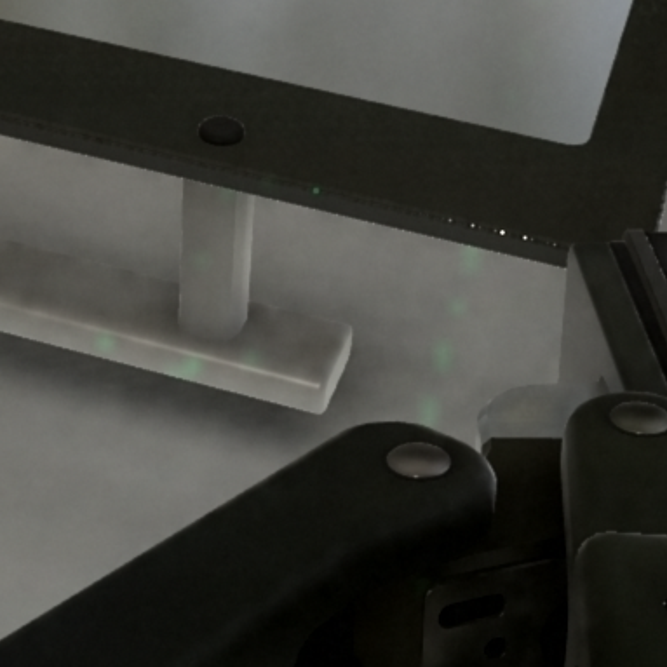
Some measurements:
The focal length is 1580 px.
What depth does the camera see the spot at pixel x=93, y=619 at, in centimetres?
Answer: 10.3 centimetres from the camera.
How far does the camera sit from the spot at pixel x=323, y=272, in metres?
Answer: Depth: 0.284 metres.
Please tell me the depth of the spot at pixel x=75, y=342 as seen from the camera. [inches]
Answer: I'd say 9.8 inches.
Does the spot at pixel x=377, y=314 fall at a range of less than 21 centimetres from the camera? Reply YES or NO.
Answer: NO.
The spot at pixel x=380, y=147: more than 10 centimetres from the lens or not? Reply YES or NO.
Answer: YES.
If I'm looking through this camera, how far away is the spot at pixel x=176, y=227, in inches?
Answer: Its depth is about 11.4 inches.
